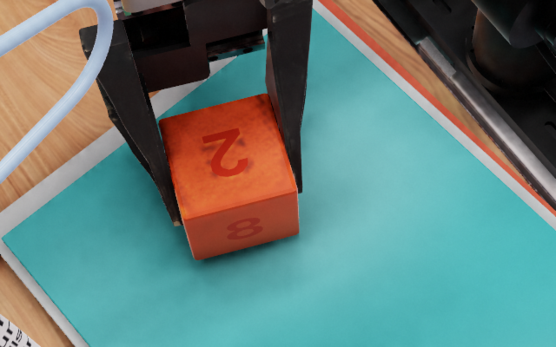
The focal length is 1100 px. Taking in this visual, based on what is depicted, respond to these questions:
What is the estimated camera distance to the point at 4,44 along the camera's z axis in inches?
10.09

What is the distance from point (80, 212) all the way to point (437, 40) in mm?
243

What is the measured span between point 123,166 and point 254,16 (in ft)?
0.46

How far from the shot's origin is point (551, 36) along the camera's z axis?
0.56 metres

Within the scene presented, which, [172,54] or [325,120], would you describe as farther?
[325,120]

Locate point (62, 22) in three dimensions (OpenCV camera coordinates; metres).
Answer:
(-0.139, -0.098, 0.717)

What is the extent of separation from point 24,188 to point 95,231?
0.06m

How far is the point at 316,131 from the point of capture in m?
0.65

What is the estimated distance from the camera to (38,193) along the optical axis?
651 mm

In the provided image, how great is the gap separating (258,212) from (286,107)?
0.06 metres

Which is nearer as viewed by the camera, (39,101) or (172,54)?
(172,54)

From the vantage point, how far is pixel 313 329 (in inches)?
23.60

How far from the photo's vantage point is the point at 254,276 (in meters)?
0.61

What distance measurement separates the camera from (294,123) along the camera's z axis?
0.58m

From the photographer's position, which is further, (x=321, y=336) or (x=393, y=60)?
(x=393, y=60)

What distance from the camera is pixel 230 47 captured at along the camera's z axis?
0.62 m

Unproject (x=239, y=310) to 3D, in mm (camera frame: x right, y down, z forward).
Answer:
(-21, 76, 607)
